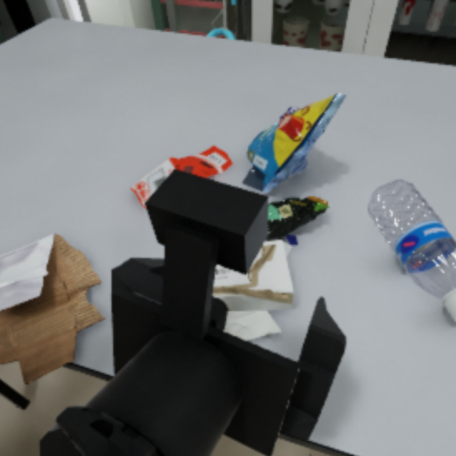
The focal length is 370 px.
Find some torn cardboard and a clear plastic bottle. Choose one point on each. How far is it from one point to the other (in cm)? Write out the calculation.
Torn cardboard: pixel (52, 298), depth ≈ 37.7 cm
Clear plastic bottle: pixel (413, 215), depth ≈ 37.9 cm
Gap in the image plane ≈ 38.0 cm
Depth gap = 37.9 - 37.7 = 0.2 cm
Distance = sqrt(gap in the image plane^2 + depth gap^2) = sqrt(38.0^2 + 0.2^2) = 38.0 cm
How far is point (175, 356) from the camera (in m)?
0.165
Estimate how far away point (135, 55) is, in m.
0.769
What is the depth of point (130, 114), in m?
0.618
